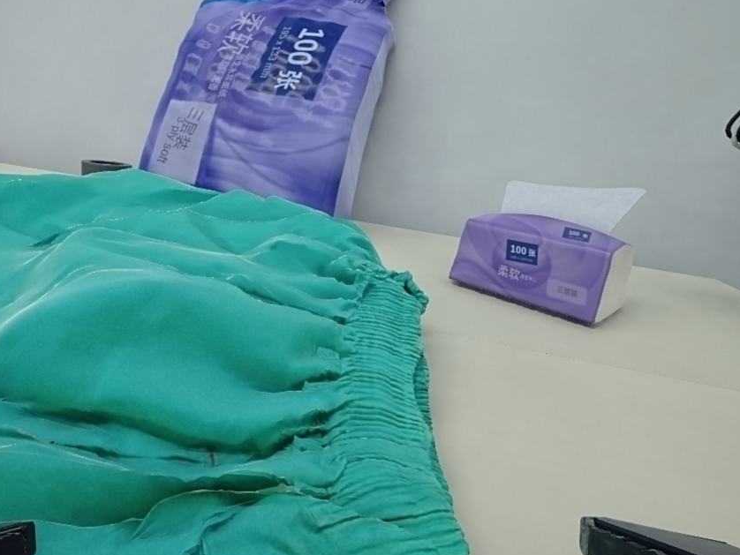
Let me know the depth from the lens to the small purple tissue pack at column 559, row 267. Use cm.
37.5 centimeters
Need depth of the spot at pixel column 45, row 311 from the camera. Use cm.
14.2 centimeters
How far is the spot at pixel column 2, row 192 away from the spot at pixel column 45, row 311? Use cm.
17.6 centimeters
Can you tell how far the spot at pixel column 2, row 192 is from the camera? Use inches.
10.5 inches
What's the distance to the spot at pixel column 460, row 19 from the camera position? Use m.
0.627 meters
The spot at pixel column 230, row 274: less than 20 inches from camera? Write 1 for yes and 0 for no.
1
